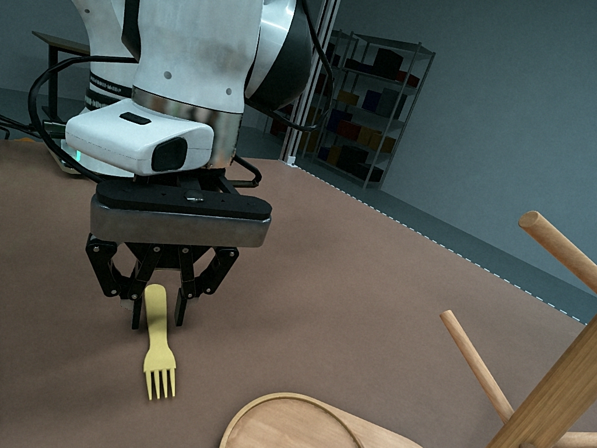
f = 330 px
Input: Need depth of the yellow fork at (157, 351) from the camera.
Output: 329 millimetres
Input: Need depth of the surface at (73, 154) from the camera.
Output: 650 millimetres
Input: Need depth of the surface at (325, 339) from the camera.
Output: 426 millimetres
